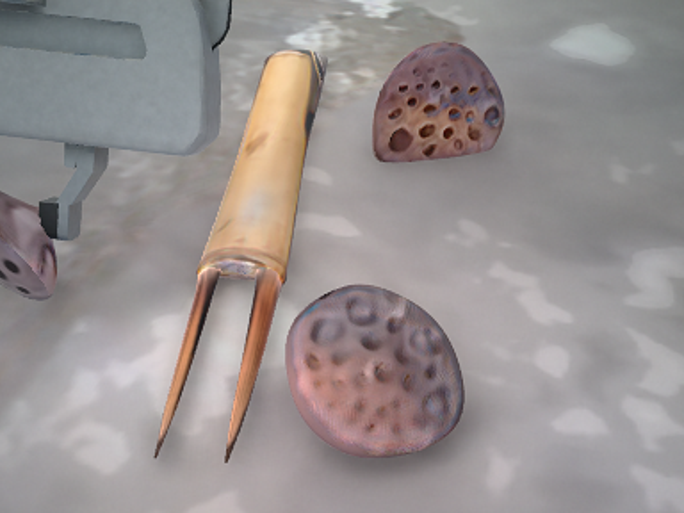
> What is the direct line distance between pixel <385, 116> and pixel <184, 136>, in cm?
17.1 centimeters.
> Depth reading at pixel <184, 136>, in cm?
39.8 centimeters.
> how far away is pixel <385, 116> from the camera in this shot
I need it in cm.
53.7 centimeters.
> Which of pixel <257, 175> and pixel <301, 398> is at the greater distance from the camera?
Pixel <257, 175>.
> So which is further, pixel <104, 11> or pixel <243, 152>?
Pixel <243, 152>.
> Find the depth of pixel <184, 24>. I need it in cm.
38.9 centimeters.
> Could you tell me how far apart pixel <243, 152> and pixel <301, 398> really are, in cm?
21.1 centimeters.
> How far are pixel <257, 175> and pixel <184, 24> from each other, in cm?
14.0 centimeters.
